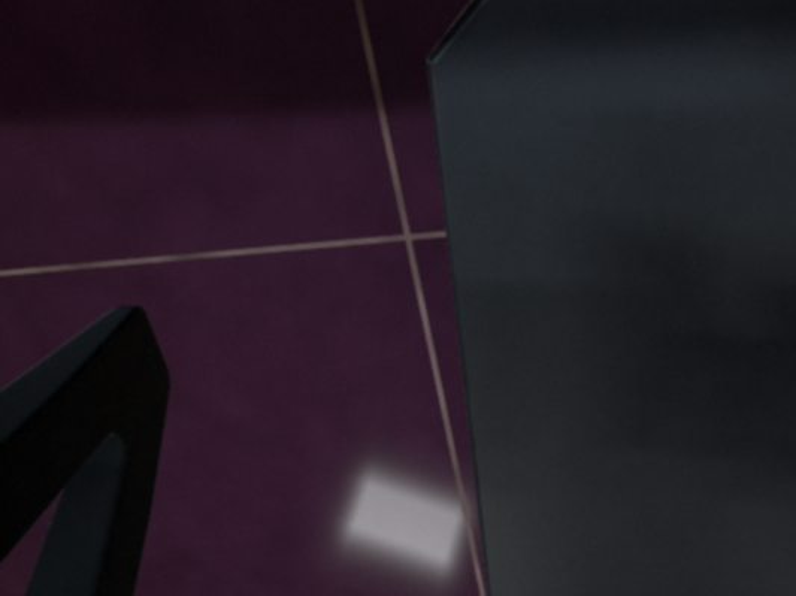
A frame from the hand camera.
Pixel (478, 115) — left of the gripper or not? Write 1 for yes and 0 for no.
1
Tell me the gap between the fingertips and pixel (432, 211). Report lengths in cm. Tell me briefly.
Right now, pixel (432, 211) is 41.4 cm from the gripper tips.
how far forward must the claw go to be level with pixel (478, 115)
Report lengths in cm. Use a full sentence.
The remaining forward travel before the fingers are even with pixel (478, 115) is 12.4 cm.
